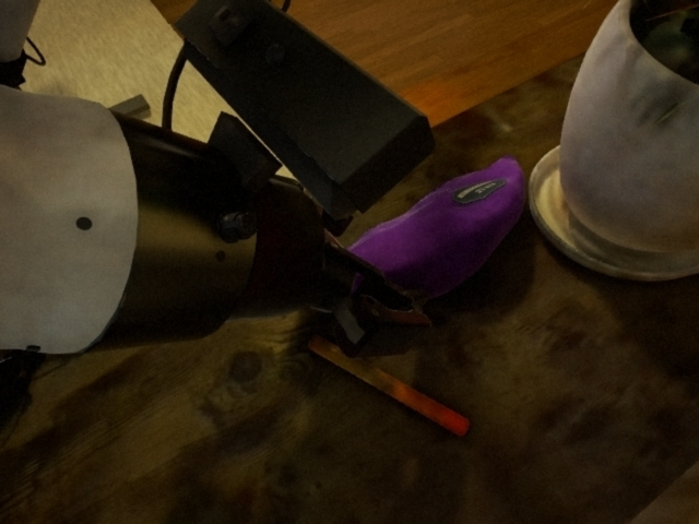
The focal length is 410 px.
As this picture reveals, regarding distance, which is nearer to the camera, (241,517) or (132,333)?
(132,333)

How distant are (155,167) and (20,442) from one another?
0.958 feet

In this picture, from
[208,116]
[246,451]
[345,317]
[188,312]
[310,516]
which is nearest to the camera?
[188,312]

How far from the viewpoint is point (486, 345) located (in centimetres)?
31.6

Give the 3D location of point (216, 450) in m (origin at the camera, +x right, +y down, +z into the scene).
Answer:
(-0.092, 0.131, 0.288)

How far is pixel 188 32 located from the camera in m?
0.185

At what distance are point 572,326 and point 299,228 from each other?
0.795 ft

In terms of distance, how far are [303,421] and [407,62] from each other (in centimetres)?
180.7

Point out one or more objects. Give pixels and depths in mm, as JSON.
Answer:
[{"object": "red-orange marker", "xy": [372, 377], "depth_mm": 297}, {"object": "purple toy", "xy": [460, 235], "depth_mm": 303}]

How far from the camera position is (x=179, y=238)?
0.133 metres

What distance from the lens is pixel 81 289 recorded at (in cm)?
11.5

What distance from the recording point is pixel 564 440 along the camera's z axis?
0.913ft

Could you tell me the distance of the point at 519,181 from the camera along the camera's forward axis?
338 mm

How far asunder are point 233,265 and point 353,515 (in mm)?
199

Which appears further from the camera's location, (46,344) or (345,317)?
(345,317)

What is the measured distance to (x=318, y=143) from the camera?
5.50 inches

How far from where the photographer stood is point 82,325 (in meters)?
0.123

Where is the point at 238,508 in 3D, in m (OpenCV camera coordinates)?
(-0.072, 0.160, 0.269)
